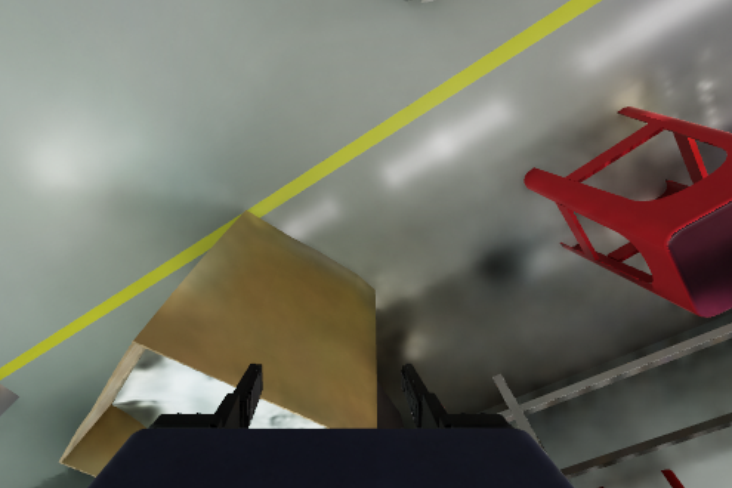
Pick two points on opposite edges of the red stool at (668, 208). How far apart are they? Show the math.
Real size ≈ 39.7 cm
Edges: (647, 289), (691, 122)
Size in the image = √((691 − 647)² + (289 − 122)²) = 173 px
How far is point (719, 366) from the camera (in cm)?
135.8
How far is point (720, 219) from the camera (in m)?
0.635
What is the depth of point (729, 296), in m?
0.704
